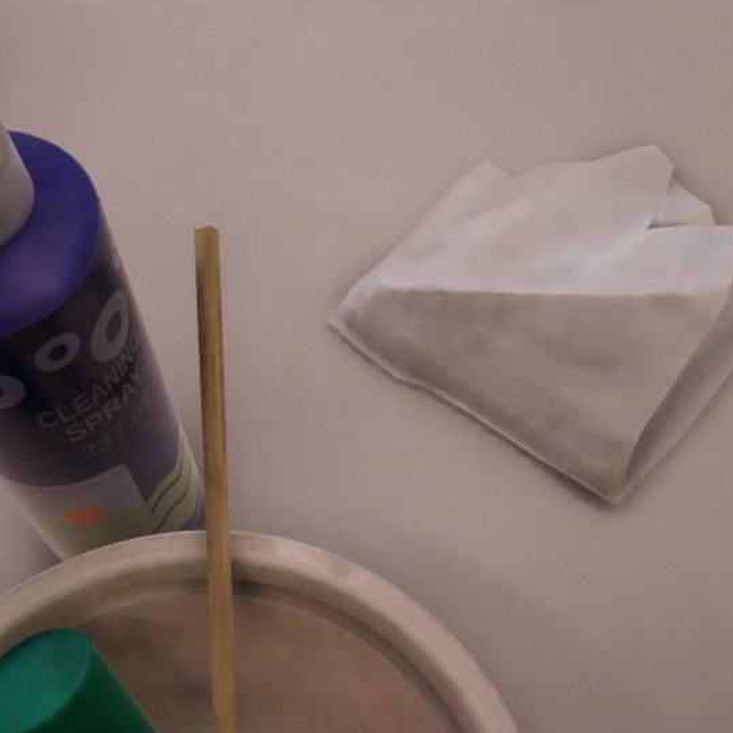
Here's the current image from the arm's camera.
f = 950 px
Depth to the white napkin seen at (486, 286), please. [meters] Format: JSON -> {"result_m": 0.312}
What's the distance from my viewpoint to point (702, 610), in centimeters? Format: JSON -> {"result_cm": 28.2}
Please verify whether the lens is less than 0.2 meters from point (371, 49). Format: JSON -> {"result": false}
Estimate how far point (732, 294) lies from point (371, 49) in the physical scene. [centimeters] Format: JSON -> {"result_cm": 18.1}
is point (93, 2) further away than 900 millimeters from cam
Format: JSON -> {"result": false}
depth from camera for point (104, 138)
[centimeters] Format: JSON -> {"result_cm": 38.0}
